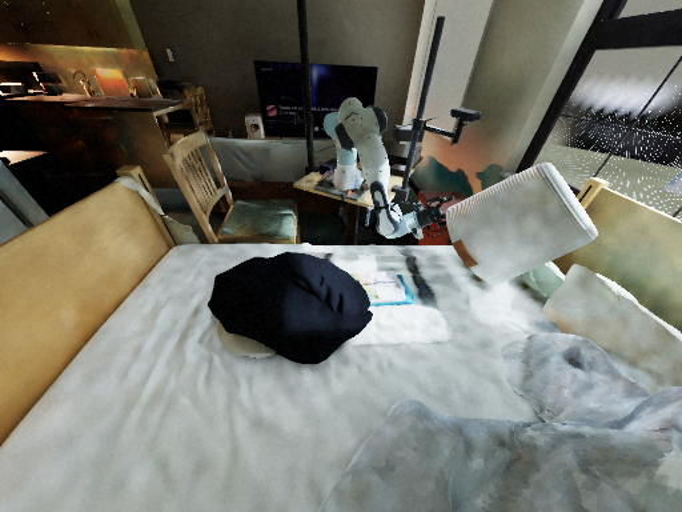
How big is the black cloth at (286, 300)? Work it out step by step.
Actual size ≈ 50.2 cm
Edge pixels: (222, 272), (359, 333)
Size in the image = √((359 - 222)² + (333 - 272)²) = 150 px
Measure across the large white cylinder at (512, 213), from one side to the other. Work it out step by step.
Actual size ≈ 34.4 cm
Edge pixels: (497, 184), (539, 266)
Size in the image = √((539 - 497)² + (266 - 184)²) = 92 px
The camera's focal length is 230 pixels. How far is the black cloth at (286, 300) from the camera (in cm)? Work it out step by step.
Depth = focal length × actual size / size in the image = 230 × 50.2 / 150 = 77.0 cm
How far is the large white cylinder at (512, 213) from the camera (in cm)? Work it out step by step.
Depth = focal length × actual size / size in the image = 230 × 34.4 / 92 = 86.0 cm
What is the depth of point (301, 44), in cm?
123.1
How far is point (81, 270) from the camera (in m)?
0.783
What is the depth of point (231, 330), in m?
0.710
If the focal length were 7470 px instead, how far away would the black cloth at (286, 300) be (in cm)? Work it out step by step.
Depth = focal length × actual size / size in the image = 7470 × 50.2 / 150 = 2500.0 cm
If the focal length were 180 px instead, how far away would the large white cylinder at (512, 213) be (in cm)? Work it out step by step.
Depth = focal length × actual size / size in the image = 180 × 34.4 / 92 = 67.3 cm
